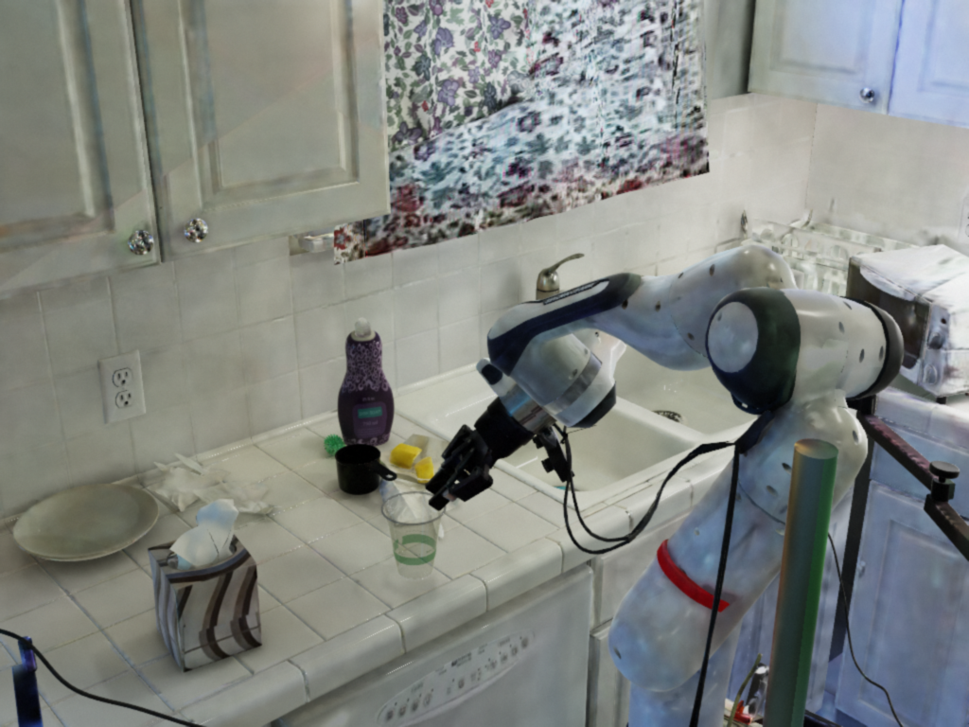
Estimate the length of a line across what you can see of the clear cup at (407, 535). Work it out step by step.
Real span ~ 12.8 cm
Opposite edges: (399, 576), (417, 491)
Span in the image = sqrt((417 - 399)**2 + (576 - 491)**2) = 87 px
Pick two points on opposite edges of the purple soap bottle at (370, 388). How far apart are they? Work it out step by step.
Real span ~ 9.3 cm
Opposite edges: (339, 388), (391, 388)
Span in the image = 391 - 339 = 52 px
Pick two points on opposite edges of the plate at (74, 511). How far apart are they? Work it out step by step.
Real span ~ 21.7 cm
Opposite edges: (13, 537), (158, 508)
Span in the image = sqrt((158 - 13)**2 + (537 - 508)**2) = 148 px
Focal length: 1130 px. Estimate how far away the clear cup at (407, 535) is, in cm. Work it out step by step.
Depth = focal length * real span / span in the image = 1130 * 12.8 / 87 = 166.3 cm
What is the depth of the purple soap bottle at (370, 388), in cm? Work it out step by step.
Depth = focal length * real span / span in the image = 1130 * 9.3 / 52 = 202.1 cm
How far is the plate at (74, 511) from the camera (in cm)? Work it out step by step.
Depth = focal length * real span / span in the image = 1130 * 21.7 / 148 = 165.7 cm
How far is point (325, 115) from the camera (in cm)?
161.0
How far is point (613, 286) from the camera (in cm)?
129.5
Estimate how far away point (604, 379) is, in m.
1.440
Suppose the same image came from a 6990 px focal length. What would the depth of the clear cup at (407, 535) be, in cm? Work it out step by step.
Depth = focal length * real span / span in the image = 6990 * 12.8 / 87 = 1028.4 cm
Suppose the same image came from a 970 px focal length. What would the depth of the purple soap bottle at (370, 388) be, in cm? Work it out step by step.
Depth = focal length * real span / span in the image = 970 * 9.3 / 52 = 173.5 cm
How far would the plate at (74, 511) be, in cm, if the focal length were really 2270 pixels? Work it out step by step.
Depth = focal length * real span / span in the image = 2270 * 21.7 / 148 = 332.8 cm
